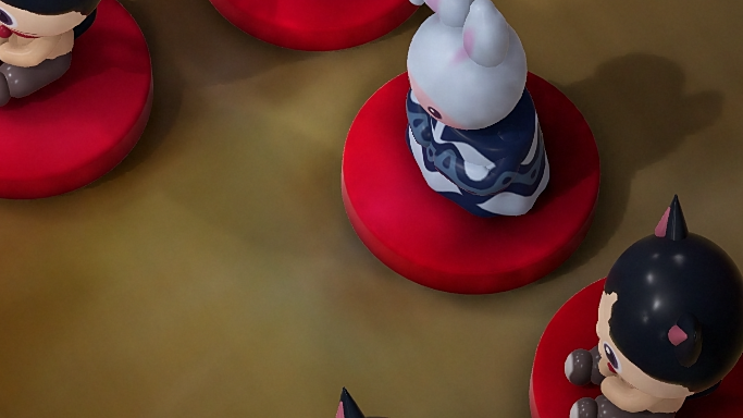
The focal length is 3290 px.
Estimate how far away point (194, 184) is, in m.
0.58
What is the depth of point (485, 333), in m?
0.57
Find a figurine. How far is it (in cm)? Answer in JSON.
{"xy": [456, 134], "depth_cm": 56.0}
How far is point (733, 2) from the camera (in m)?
0.60
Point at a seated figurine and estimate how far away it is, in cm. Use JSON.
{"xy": [9, 97], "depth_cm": 57.8}
